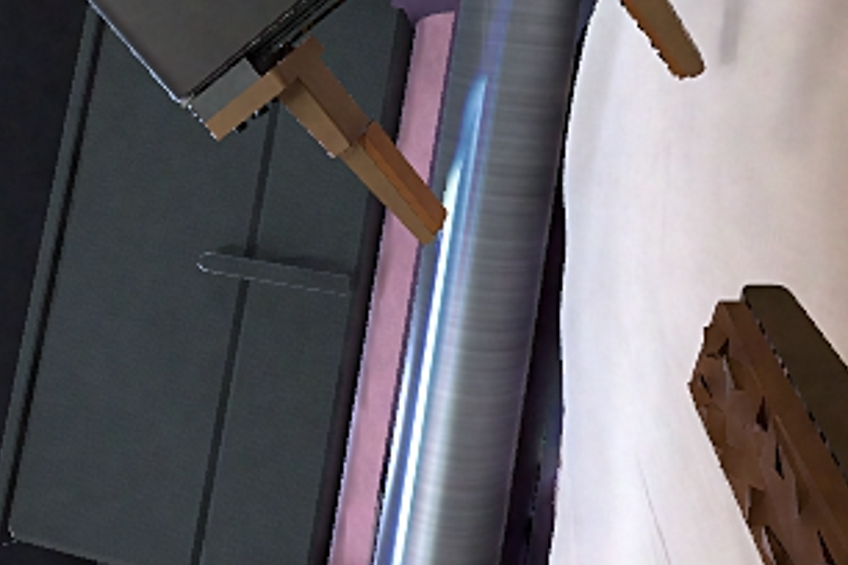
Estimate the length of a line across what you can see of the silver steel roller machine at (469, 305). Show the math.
Real size ≈ 19.0 cm
Edges: (415, 297), (534, 315)
Size in pixels = sqrt((534 - 415)^2 + (315 - 297)^2) = 120 px
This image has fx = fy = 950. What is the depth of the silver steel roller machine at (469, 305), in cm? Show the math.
Depth = focal length * real size / size in pixels = 950 * 19.0 / 120 = 150.4 cm
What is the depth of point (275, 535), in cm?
172.5
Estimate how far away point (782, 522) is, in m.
0.07
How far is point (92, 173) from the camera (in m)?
1.92
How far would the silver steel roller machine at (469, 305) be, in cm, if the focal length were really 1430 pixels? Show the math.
Depth = focal length * real size / size in pixels = 1430 * 19.0 / 120 = 226.4 cm
